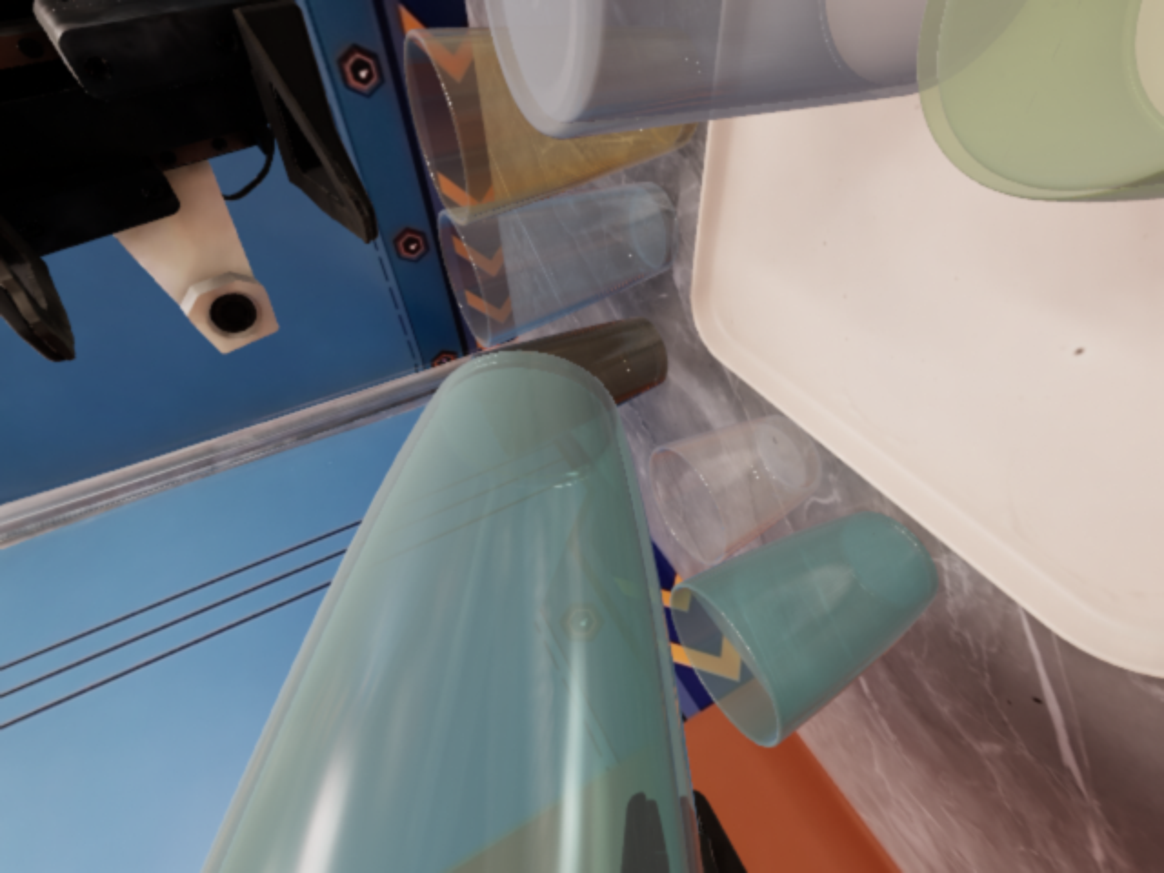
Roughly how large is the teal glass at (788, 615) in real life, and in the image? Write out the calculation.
Real span ~ 13.1 cm
Edges: (702, 685), (902, 525)
Apparent span = sqrt((902 - 702)**2 + (685 - 525)**2) = 256 px
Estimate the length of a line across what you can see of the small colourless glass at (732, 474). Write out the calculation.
Real span ~ 6.3 cm
Edges: (702, 433), (770, 526)
Apparent span = sqrt((770 - 702)**2 + (526 - 433)**2) = 115 px
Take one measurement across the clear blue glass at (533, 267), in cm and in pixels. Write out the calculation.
Real span ~ 15.5 cm
Edges: (449, 280), (678, 246)
Apparent span = sqrt((678 - 449)**2 + (280 - 246)**2) = 232 px
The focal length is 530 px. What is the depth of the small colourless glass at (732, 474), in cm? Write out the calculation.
Distance = focal length * real span / apparent span = 530 * 6.3 / 115 = 29.0 cm
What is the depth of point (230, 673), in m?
0.55
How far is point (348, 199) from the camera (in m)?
0.19
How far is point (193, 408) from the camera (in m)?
0.71
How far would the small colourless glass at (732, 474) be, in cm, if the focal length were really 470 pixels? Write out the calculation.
Distance = focal length * real span / apparent span = 470 * 6.3 / 115 = 25.7 cm
